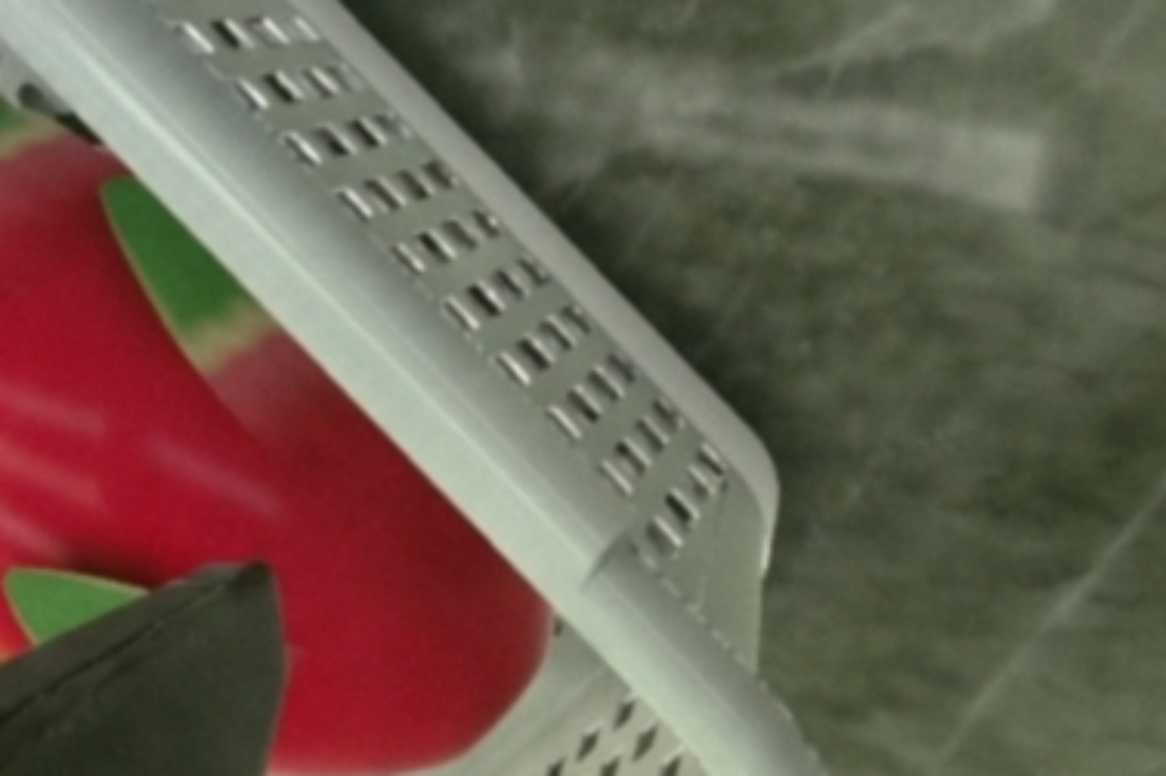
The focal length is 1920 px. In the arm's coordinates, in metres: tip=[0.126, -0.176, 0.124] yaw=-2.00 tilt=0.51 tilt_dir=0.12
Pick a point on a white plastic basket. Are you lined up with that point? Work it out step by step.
White plastic basket: pixel (193, 109)
Where the gripper would land: (1144, 40)
Error right in the image ≈ -0.088 m
Error up in the image ≈ 0.008 m (measured parallel to the ground, though from here the point appears below the landing spot)
Image right, in the arm's axes = (cos(yaw), sin(yaw)) = (cos(-2.00), sin(-2.00)) = (-0.416, -0.909)
Image up, in the arm's axes = (-sin(yaw), cos(yaw)) = (0.909, -0.416)
Move = error right × image right + error up × image up = -0.088 × (-0.416, -0.909) + 0.008 × (0.909, -0.416) = (0.044, 0.077) m
New position = tip + move = (0.126, -0.176) + (0.044, 0.077) = (0.170, -0.099) m
Length of the move = √(0.044² + 0.077²) = 0.089 m
Lined up (within 0.02 m)? 0.089 ≥ 0.02, so no
